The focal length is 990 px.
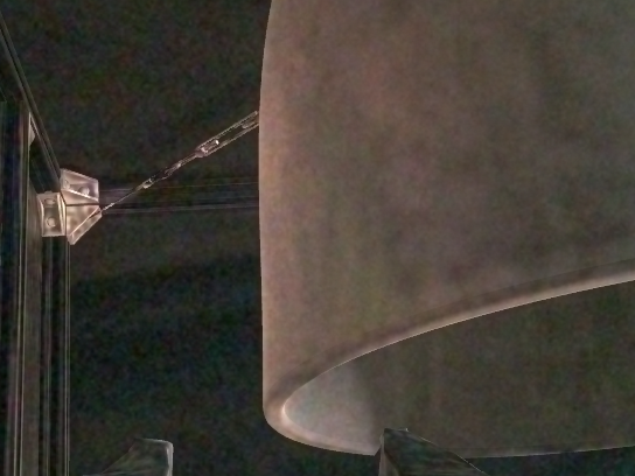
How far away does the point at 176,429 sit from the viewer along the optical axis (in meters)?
0.795

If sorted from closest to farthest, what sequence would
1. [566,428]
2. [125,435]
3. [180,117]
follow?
[566,428] < [180,117] < [125,435]

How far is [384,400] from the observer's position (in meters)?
0.208

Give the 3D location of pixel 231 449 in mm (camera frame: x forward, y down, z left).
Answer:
(788, 169, 69)

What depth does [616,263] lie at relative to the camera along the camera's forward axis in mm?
110

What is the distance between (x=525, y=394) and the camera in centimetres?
22.2

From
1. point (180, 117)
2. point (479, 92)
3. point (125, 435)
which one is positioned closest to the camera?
point (479, 92)

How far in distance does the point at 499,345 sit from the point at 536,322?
0.010 m

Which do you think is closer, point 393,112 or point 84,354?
point 393,112

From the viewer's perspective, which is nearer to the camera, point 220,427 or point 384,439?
point 384,439

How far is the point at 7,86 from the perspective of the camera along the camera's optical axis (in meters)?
0.645

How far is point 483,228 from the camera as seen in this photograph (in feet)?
0.391

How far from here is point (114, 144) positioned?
2.547 ft

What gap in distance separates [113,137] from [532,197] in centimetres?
68.0

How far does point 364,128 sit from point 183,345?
0.692 m

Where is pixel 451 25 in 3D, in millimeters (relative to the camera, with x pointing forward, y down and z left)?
(132, -28, -17)

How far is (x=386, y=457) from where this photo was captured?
137 mm

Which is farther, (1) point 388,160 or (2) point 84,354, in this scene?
(2) point 84,354

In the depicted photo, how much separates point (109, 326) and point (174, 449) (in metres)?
0.117

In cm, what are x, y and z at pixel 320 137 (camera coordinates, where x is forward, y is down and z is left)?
(14.4, -1.5, 0.0)

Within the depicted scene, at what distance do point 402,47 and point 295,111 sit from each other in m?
0.023

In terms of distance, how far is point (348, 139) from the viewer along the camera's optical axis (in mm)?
139

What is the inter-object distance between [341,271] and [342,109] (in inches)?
0.95
